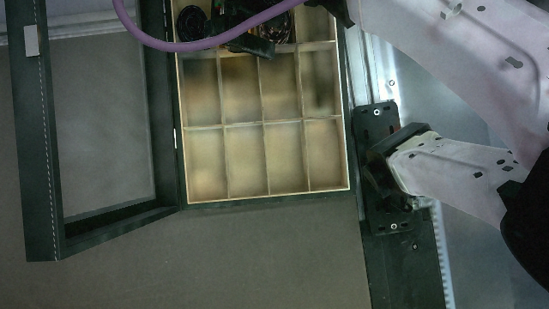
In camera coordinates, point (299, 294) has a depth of 60.4 cm.
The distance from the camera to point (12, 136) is 58.2 cm.
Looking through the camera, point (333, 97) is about 60.1 cm away.
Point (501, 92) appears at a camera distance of 20.7 cm.
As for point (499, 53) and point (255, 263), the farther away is point (255, 263).
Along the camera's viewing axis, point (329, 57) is 60.1 cm out.
